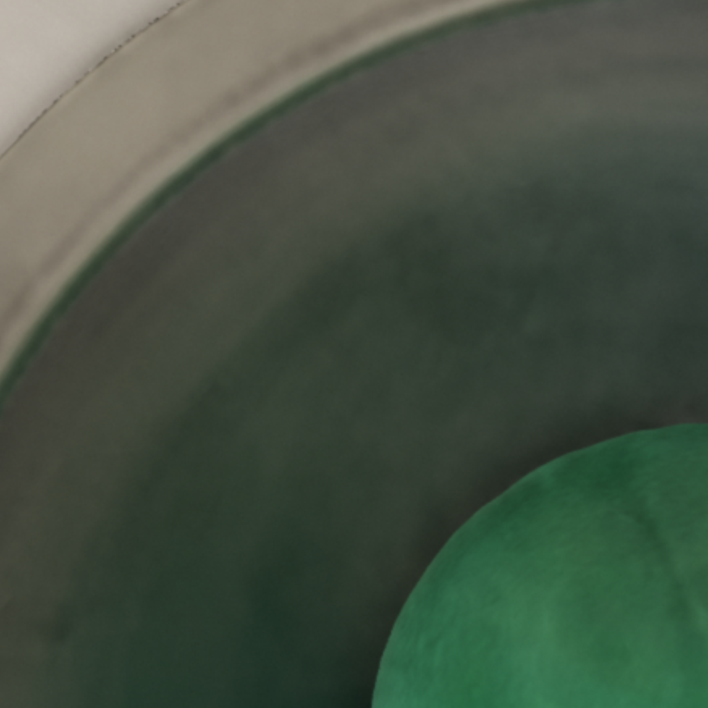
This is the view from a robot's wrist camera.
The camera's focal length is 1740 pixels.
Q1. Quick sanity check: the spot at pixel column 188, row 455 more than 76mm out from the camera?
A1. Yep

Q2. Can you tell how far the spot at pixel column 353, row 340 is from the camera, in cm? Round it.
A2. 19cm

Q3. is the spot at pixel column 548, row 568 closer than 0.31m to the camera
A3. Yep

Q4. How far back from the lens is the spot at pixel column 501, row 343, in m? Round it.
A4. 0.20m

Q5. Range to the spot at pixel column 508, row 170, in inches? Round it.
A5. 7in

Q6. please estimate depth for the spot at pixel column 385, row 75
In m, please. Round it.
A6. 0.15m

